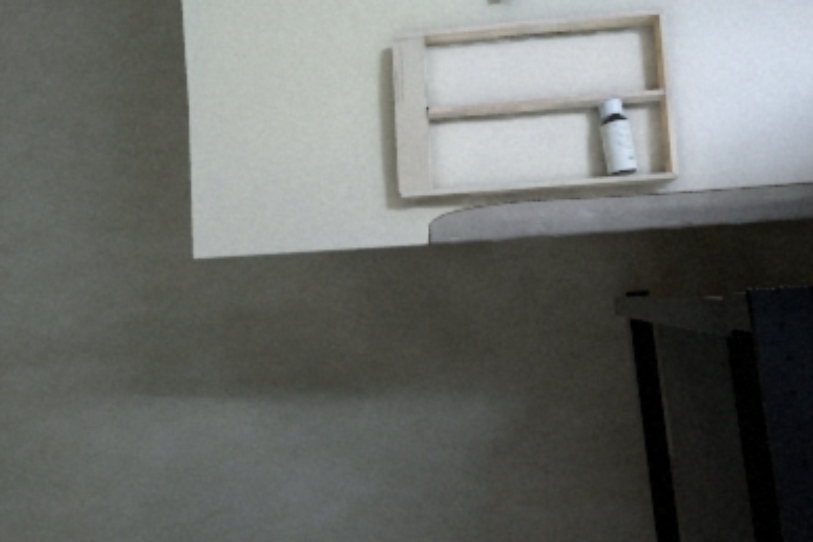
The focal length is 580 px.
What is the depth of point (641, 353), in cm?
110.2
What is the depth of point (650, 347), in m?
1.101
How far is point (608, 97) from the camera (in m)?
0.599
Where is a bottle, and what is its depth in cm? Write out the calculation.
Location: (622, 139)
Edge pixels: (612, 113), (623, 175)
Size in pixels = √((623 - 612)² + (175 - 113)²) = 63 px
True size ≈ 6.5 cm
Distance from the camera = focal length × true size / size in pixels = 580 × 6.5 / 63 = 59.8 cm
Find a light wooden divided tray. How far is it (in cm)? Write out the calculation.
Location: (467, 114)
Edge pixels: (395, 117), (671, 95)
Size in pixels = √((671 - 395)² + (117 - 95)²) = 277 px
True size ≈ 28.5 cm
Distance from the camera = focal length × true size / size in pixels = 580 × 28.5 / 277 = 59.7 cm
